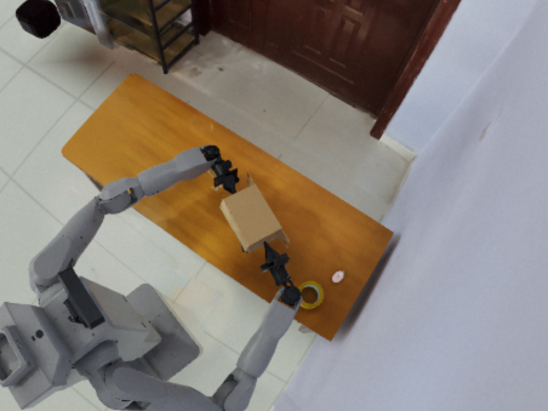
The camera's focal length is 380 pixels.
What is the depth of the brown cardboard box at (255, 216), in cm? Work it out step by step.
Actual span ~ 16.1 cm
Endpoints: (232, 231), (270, 208)
Span in pixels = sqrt((270 - 232)**2 + (231 - 208)**2) = 44 px
Depth = focal length * actual span / span in pixels = 380 * 16.1 / 44 = 139.0 cm
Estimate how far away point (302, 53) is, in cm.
264.6
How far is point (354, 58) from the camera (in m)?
2.41
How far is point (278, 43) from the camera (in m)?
2.68
